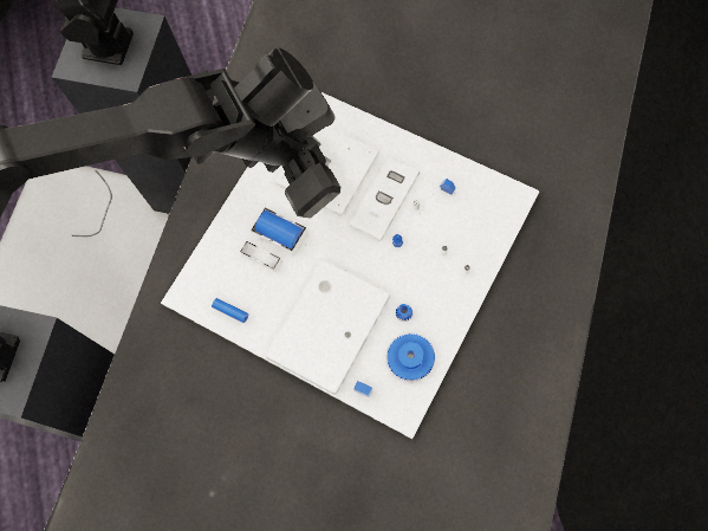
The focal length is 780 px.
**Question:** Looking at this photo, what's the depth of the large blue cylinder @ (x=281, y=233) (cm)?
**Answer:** 104.9

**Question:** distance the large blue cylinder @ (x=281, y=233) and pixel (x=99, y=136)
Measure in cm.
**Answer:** 34.3

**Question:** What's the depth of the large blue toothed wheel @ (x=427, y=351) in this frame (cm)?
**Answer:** 100.6

